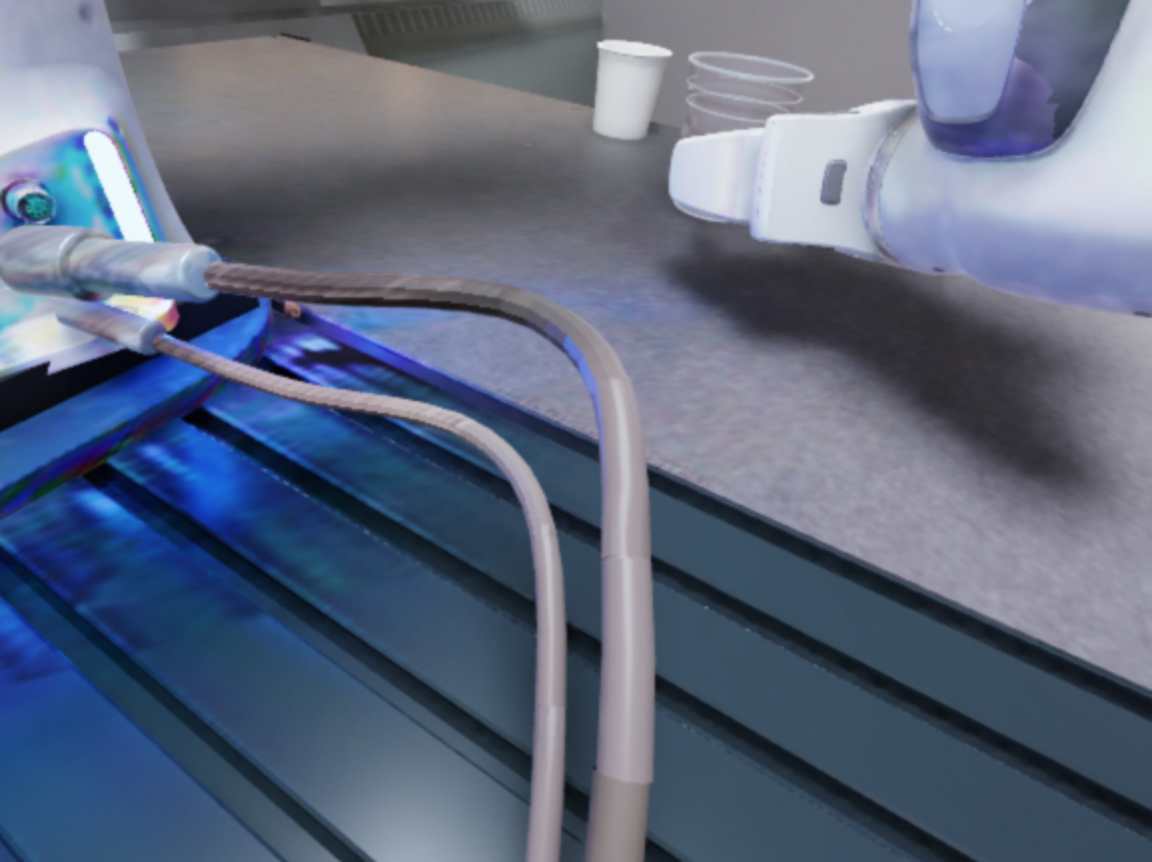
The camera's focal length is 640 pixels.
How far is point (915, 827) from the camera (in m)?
0.182
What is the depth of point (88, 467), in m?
0.260
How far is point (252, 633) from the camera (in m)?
0.209
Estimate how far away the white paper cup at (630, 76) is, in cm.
78.5
